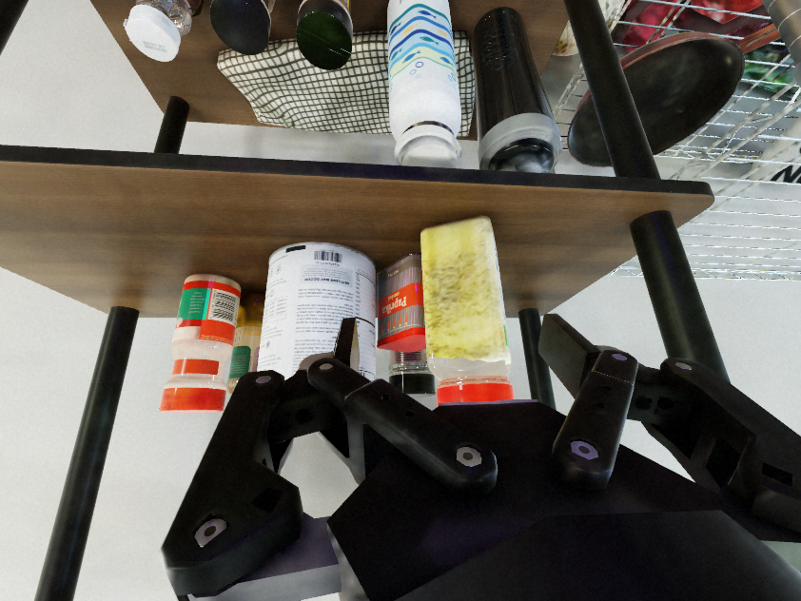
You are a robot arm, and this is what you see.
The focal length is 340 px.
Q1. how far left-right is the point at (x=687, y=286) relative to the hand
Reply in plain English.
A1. Close to 0.184 m right.

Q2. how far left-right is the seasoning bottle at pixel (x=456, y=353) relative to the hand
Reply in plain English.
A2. Close to 0.016 m right.

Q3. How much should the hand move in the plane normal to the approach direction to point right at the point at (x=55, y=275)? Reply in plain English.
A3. It's 0.354 m left and 0.027 m down in the gripper's frame.

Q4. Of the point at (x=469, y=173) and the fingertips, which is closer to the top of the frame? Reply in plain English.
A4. The point at (x=469, y=173) is nearer the top of the frame than the fingertips.

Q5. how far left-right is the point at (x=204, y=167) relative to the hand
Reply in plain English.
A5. Close to 0.140 m left.

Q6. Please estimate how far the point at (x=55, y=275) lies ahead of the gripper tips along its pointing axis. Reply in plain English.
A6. That'd be 0.185 m.

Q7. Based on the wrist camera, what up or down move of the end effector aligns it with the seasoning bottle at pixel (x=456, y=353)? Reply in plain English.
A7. Just 0.045 m down.

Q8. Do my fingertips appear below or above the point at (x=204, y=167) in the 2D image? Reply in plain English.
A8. In the 2D image, the fingertips are below the point at (x=204, y=167).

